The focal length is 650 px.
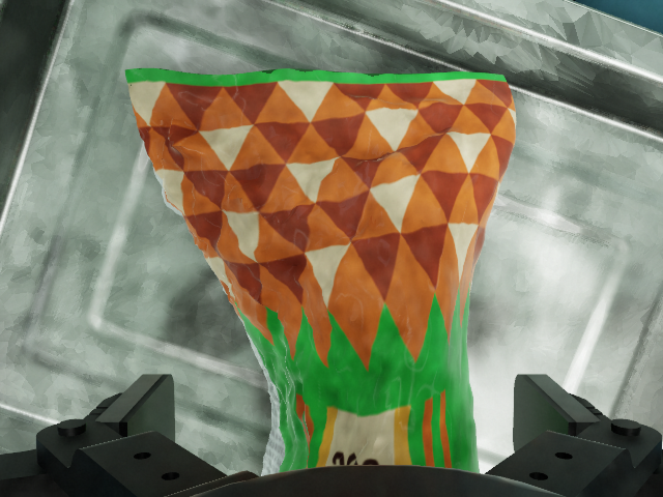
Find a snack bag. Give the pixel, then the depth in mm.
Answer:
(395, 198), 139 mm

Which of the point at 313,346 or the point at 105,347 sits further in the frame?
the point at 105,347

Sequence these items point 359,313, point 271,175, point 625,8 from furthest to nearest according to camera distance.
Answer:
1. point 625,8
2. point 271,175
3. point 359,313

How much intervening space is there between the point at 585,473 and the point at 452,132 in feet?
0.274

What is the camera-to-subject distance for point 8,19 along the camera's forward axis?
17.4 cm

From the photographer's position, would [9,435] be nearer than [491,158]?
No

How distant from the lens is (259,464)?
7.91 inches

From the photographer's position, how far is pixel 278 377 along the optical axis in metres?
0.164

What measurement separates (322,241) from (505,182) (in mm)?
78

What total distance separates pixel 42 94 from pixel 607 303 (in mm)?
177

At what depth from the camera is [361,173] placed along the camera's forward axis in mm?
142

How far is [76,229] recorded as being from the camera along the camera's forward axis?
0.193 m

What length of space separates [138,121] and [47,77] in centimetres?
4.9

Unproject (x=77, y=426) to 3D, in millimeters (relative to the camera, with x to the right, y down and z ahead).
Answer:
(-46, 32, 117)

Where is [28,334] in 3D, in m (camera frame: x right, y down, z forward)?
(-0.091, 0.026, 0.197)

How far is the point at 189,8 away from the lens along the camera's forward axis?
0.188 metres

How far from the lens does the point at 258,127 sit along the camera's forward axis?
0.152 metres

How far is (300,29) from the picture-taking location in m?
0.189
